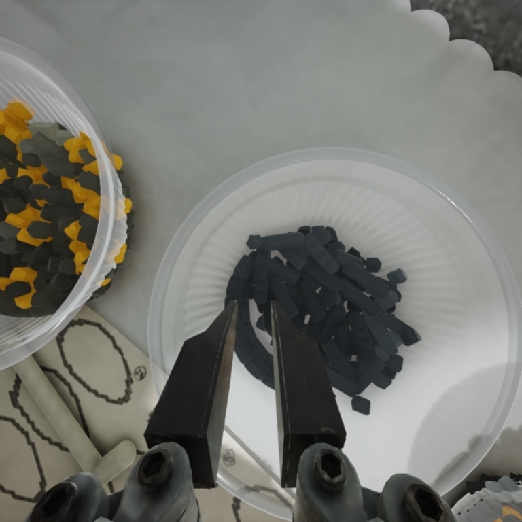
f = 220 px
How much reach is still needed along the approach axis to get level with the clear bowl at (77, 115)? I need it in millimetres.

around 33 millimetres

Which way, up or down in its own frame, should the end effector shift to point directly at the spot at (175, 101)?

up

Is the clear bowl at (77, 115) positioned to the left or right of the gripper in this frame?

left

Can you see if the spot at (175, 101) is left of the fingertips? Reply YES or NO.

YES

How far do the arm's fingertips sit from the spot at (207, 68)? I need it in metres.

around 0.161 metres

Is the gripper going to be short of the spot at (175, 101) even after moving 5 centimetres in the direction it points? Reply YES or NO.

YES

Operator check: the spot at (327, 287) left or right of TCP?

right

